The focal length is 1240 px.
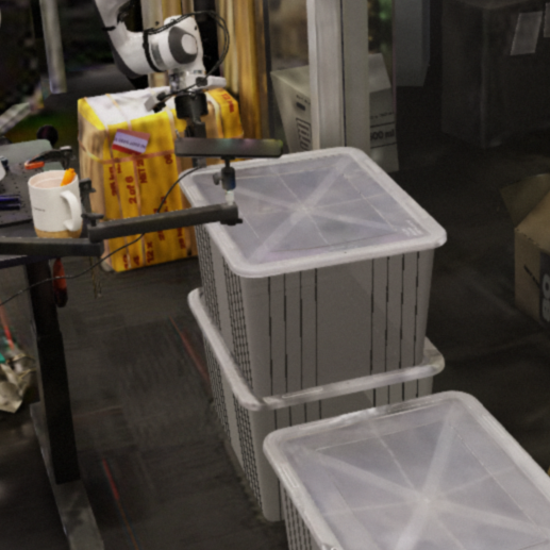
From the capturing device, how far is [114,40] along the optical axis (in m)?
2.754

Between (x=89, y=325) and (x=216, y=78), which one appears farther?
(x=89, y=325)

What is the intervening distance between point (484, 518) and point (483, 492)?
7.5 cm

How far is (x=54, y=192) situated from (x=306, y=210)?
67.7cm

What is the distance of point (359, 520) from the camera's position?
2212 millimetres

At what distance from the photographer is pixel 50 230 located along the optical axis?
7.309ft

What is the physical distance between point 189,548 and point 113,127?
1473 millimetres

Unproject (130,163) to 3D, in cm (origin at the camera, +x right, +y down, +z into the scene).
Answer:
(-43.4, -33.5, 372.1)

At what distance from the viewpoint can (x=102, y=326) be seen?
3536 mm

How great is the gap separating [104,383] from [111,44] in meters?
0.941

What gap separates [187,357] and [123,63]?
2.970 ft

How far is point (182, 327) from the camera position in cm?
350.7

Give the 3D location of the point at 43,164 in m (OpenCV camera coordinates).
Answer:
(-0.481, -0.229, 2.573)

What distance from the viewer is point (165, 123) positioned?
371.8 centimetres

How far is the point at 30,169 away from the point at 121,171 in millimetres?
1160

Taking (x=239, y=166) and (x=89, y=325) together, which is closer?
(x=239, y=166)

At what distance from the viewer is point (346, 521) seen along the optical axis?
221.3 centimetres

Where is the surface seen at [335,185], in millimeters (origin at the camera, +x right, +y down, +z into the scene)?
(137, -202, 2800)

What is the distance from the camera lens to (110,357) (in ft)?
11.072

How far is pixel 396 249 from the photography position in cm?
246.6
